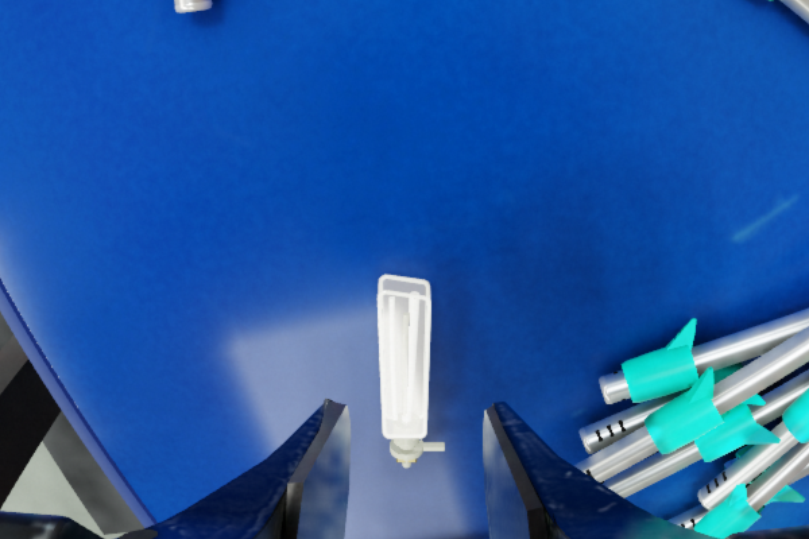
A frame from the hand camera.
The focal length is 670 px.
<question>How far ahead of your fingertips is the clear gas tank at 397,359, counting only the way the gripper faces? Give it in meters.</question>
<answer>0.030 m</answer>
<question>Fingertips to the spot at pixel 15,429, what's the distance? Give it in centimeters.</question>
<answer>30.1 cm</answer>
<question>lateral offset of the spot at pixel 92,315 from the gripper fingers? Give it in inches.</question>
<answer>left by 3.8 in</answer>
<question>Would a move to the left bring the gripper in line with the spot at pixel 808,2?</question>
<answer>no</answer>
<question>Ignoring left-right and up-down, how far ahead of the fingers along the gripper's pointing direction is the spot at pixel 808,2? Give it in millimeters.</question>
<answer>66 mm</answer>
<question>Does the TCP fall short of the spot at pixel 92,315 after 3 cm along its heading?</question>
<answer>yes</answer>
